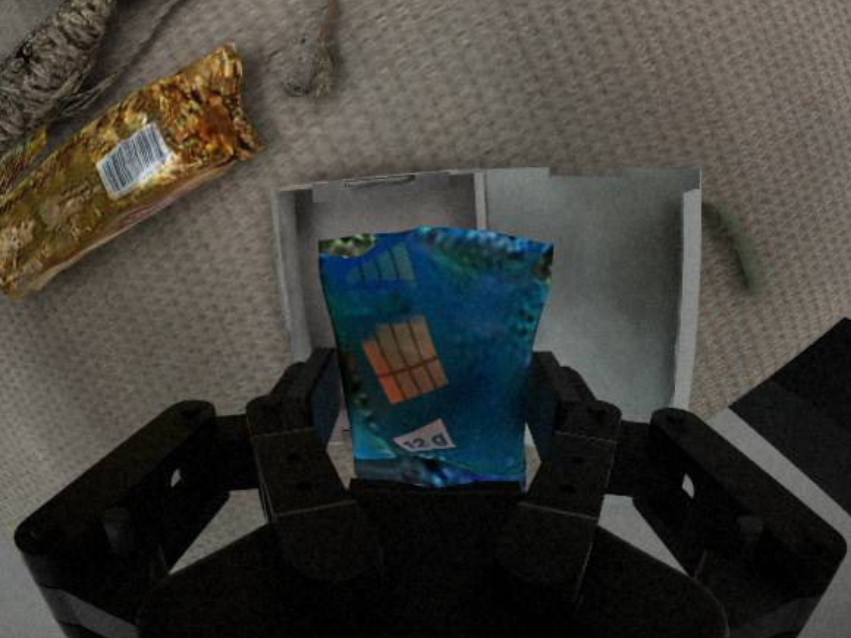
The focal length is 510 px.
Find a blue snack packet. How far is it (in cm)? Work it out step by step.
Position in the image: (449, 355)
Edge pixels: (337, 352), (531, 361)
Size in the image = √((531 - 337)² + (361 - 352)²) = 194 px
Physical size ≈ 5.4 cm
Distance from the camera = focal length × physical size / size in the image = 510 × 5.4 / 194 = 14.2 cm
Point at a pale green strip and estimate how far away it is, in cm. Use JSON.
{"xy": [753, 283], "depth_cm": 25.9}
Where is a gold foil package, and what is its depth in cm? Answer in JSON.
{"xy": [121, 181], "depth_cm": 20.5}
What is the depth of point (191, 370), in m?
0.276
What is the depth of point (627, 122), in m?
0.251
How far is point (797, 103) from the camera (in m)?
0.248
